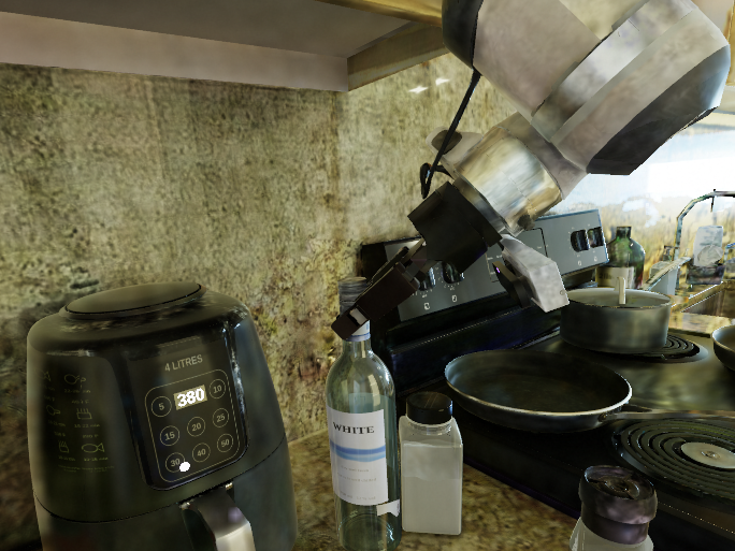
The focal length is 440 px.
(1) The clear glass bottle at (372, 508) is how far from the pot at (590, 329)? Write numbers in words.
Solution: seven hundred twenty-nine millimetres
(2) The black air fryer at (183, 396) is how far from the jar at (428, 452)? Write numbers in words.
Solution: three hundred six millimetres
(3) The spot at pixel (61, 412) is how far from the black frying pan at (589, 391)? Write numbers in words.
Solution: seven hundred ninety-five millimetres
(4) The spot at pixel (241, 547) is how far from the spot at pixel (471, 527)? Write numbers in words.
Solution: three hundred forty-one millimetres
(5) The spot at pixel (669, 45) is how far from the spot at pixel (87, 84)? Write numbers in words.
Solution: five hundred fifty-eight millimetres
(6) The spot at pixel (580, 394) is how far from the spot at pixel (5, 158)? Write numbers in words.
Solution: eight hundred ninety-eight millimetres
(7) depth of the clear glass bottle at (372, 508)
Write numbers in words.
Solution: four hundred fifty-five millimetres
